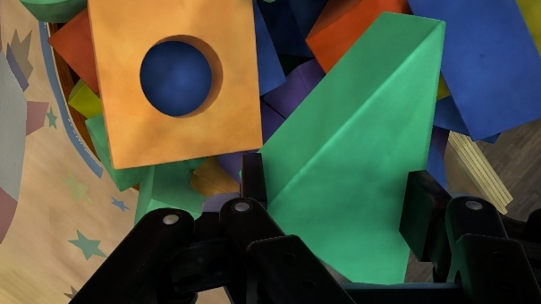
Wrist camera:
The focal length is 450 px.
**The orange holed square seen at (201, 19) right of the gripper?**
No

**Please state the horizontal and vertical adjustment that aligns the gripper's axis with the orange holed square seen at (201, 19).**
Left: 1.8 in / up: 1.8 in.

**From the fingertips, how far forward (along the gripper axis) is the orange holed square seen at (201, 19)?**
Approx. 2.6 in.

